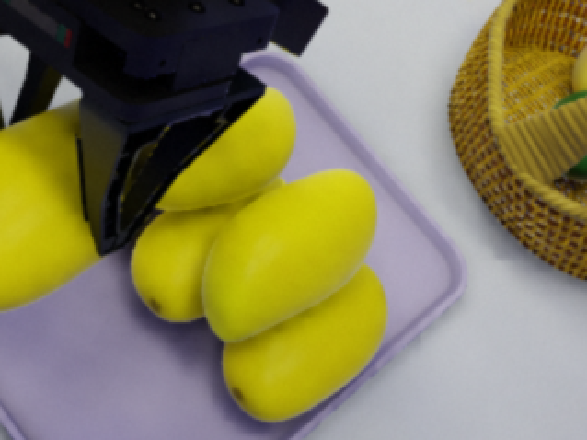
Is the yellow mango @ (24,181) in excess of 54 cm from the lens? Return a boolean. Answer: false
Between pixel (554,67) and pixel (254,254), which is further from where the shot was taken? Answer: pixel (554,67)
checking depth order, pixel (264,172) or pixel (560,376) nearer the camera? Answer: pixel (264,172)
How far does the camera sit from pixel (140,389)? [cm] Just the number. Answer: 47.0
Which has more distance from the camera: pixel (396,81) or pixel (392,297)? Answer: pixel (396,81)
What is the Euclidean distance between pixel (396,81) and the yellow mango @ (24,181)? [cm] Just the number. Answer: 40.2
